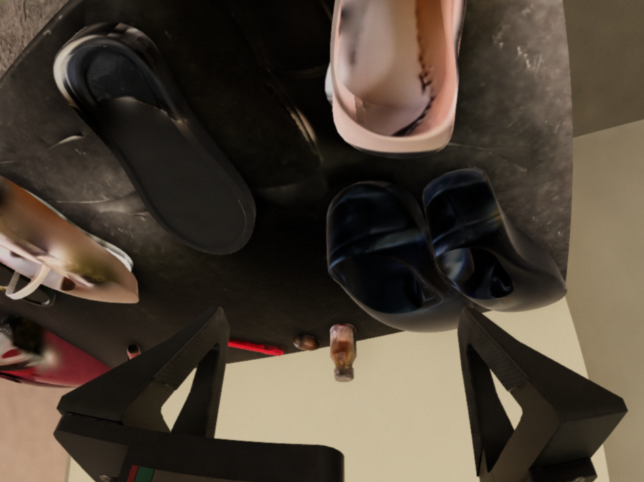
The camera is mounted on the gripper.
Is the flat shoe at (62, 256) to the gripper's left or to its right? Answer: left
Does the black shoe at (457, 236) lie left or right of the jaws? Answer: right
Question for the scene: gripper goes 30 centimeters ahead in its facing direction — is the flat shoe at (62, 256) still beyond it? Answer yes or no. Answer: no
